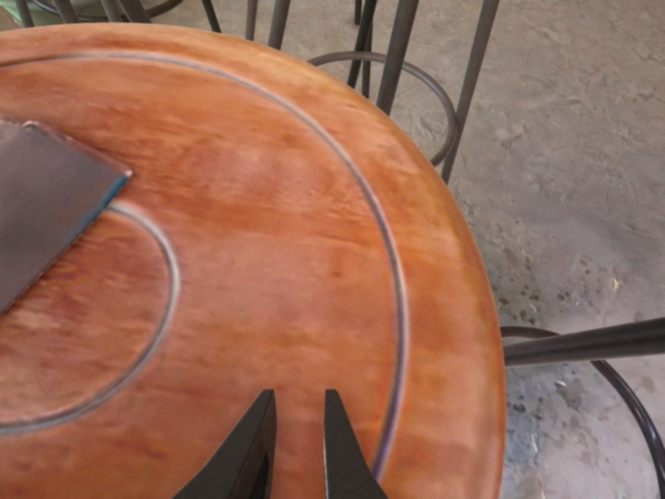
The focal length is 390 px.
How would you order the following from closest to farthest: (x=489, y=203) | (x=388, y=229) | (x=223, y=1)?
(x=388, y=229) → (x=489, y=203) → (x=223, y=1)

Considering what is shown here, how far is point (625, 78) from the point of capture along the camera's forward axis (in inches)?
58.87

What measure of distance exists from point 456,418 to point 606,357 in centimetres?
25.4

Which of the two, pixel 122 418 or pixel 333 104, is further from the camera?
pixel 333 104

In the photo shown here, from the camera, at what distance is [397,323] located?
0.140 metres

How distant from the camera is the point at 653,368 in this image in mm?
980

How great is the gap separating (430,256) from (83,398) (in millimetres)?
130

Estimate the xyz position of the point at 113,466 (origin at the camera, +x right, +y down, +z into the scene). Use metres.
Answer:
(-0.066, 0.065, 0.118)

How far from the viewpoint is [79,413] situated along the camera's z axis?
0.125 meters

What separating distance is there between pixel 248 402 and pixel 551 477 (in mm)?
973

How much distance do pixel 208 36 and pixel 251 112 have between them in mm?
62

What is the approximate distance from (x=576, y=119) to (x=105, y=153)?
5.163 ft

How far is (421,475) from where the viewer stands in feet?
0.388

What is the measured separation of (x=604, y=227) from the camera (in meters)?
1.162

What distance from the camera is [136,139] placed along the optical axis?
0.176 meters

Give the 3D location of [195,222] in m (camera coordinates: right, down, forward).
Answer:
(-0.056, -0.011, 0.160)

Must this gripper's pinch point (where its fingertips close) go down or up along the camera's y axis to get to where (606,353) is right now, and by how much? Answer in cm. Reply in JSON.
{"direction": "down", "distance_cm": 3.9}

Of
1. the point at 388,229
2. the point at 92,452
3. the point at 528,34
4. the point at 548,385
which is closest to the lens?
the point at 92,452

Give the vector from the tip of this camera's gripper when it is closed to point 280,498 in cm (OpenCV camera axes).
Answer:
(-0.6, 3.0, 0.7)

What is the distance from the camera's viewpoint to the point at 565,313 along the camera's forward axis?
1019 millimetres

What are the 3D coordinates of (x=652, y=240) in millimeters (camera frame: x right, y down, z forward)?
(947, -26, 1160)

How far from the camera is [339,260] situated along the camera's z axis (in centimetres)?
15.2

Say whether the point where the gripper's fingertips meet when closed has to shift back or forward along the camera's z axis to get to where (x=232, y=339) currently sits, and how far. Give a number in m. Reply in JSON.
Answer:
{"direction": "forward", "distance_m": 0.030}

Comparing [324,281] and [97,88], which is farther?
[97,88]

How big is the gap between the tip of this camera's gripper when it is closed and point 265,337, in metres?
0.036

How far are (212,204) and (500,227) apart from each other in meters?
1.091

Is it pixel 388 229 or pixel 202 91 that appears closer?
pixel 388 229
